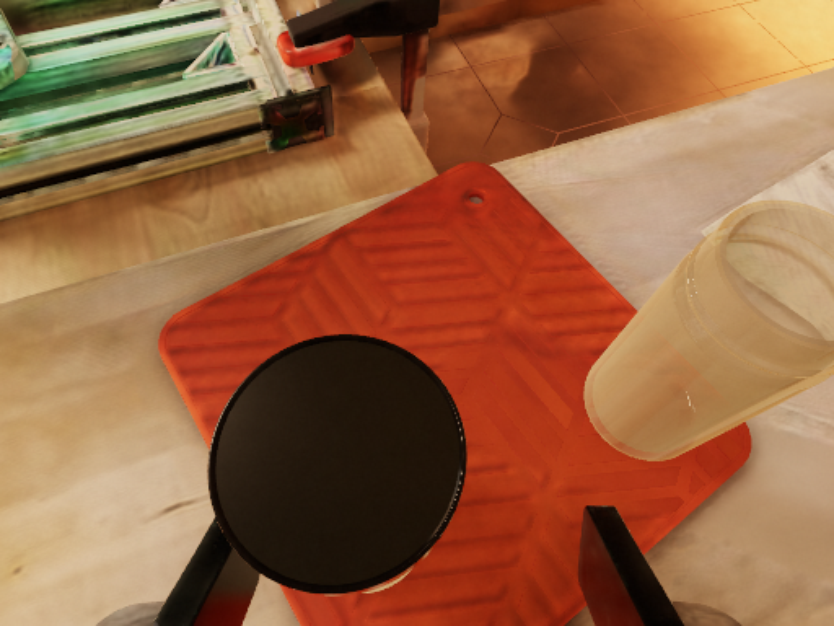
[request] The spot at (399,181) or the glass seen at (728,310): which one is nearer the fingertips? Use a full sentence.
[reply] From the fingertips, the nearer of the spot at (399,181) and the glass seen at (728,310) is the glass seen at (728,310).
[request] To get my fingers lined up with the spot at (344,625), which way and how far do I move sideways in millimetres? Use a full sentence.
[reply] Seen from the wrist camera, the spot at (344,625) is offset from the fingertips by 25 mm left.
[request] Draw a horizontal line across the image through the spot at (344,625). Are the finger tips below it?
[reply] No.
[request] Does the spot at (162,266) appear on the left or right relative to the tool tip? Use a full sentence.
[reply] To grasp the spot at (162,266), the jaws have to slide left.
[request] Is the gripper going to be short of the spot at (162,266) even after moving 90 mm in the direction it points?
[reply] yes
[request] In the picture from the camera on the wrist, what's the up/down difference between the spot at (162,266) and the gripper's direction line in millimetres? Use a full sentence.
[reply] To line the gripper up with the spot at (162,266) in its own frame, it must move 39 mm up.
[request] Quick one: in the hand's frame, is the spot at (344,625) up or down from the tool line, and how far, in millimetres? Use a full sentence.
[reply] The up/down move of the end effector in its own frame that lines it up with the spot at (344,625) is 65 mm down.
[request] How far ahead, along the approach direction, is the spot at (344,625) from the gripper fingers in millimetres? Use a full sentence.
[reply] Moving straight along its axis, the tool tip reaches the level of the spot at (344,625) after 28 mm.
